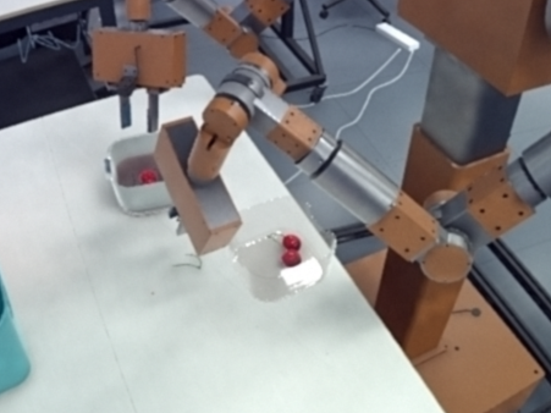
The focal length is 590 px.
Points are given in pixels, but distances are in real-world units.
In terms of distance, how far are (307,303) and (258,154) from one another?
0.377 m

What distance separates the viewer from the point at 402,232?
658mm

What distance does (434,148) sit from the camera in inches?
39.42

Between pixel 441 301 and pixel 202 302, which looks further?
pixel 441 301

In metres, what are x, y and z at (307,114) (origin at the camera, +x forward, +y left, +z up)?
(2.632, -0.142, 0.413)

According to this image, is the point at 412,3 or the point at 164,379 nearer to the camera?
the point at 164,379

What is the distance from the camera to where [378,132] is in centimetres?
254.2

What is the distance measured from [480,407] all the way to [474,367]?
0.379 feet

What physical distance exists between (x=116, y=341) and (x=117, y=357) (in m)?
0.029

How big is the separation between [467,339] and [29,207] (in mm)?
1105

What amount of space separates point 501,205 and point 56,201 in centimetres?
80.2

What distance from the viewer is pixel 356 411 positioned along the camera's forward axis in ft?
2.564

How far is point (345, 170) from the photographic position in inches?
24.70

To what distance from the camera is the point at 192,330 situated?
0.877 meters

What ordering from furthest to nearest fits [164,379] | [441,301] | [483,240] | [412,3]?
[441,301], [412,3], [164,379], [483,240]

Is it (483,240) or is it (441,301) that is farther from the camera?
(441,301)

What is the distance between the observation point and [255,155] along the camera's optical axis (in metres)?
1.178

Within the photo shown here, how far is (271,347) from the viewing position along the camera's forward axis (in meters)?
0.857

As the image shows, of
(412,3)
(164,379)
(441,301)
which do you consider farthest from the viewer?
(441,301)

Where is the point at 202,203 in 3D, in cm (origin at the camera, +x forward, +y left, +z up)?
(70.5, 8.8, 0.4)

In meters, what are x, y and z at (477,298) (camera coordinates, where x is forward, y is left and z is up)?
(1.563, -0.559, -0.250)

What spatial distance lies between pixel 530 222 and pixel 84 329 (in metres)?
1.822

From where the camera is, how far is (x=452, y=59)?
0.874m
